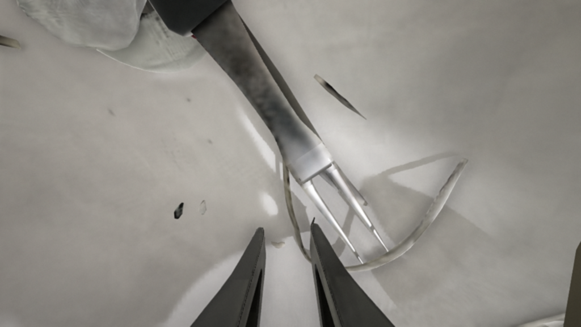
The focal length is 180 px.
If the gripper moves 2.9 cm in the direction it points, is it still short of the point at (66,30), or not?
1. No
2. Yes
1
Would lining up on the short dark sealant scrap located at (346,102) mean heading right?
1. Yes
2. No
1
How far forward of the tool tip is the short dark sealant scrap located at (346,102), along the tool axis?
1.5 cm
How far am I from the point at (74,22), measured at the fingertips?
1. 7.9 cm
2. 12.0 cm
2
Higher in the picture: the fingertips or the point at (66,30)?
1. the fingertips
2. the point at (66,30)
2
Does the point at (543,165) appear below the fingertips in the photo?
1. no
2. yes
1
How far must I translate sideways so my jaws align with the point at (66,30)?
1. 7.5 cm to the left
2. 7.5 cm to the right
1
